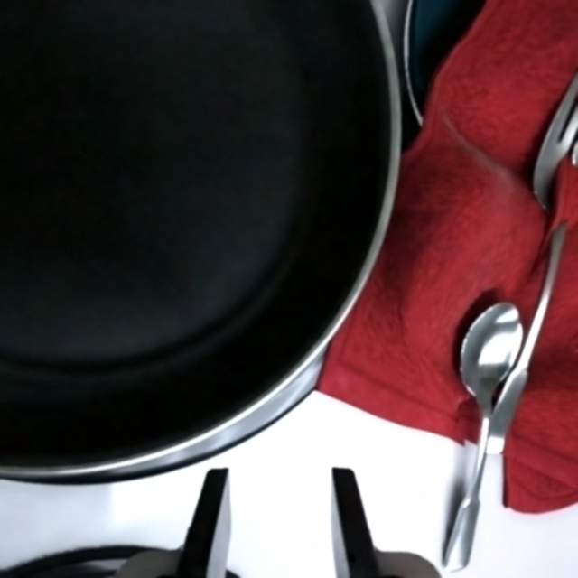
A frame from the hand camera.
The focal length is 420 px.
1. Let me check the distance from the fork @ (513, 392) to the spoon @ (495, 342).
2.6 cm
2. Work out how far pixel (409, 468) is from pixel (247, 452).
8.3 cm
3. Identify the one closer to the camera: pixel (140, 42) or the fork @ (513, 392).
pixel (140, 42)
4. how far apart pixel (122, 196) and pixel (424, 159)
10.9 cm
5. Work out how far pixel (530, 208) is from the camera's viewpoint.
17.7 cm
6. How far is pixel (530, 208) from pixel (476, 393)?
8.6 cm
